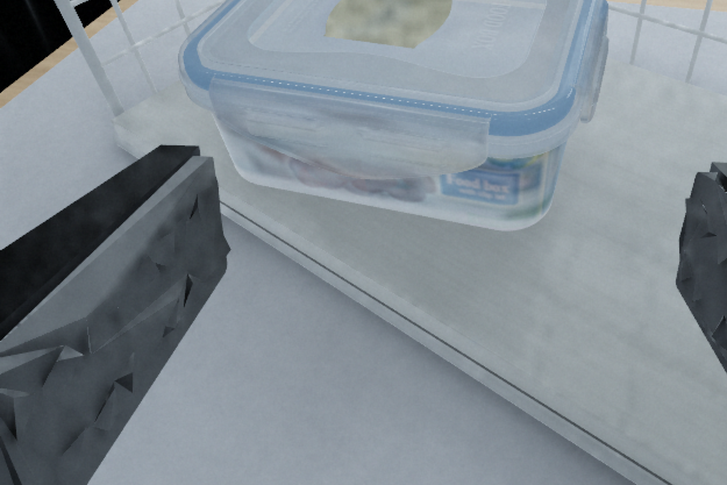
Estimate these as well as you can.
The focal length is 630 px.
How far in front of the tool tip does the spot at pixel 519,279 sit along the approach axis, ignoring sideways offset?
(1) 0.199 m
(2) 0.094 m
Answer:
(2) 0.094 m
How far in front of the tool tip does the spot at pixel 244,36 sit along the approach axis, ignoring sideways offset?
(1) 0.131 m
(2) 0.189 m
Answer:
(1) 0.131 m
Is the spot at pixel 519,279 located on the left relative to the gripper in this image?
(1) No
(2) Yes
Answer:
(1) No
what's the side-to-side gap from the fingers to the spot at pixel 244,36
(1) left by 0.066 m
(2) right by 0.066 m
Answer:
(1) left by 0.066 m
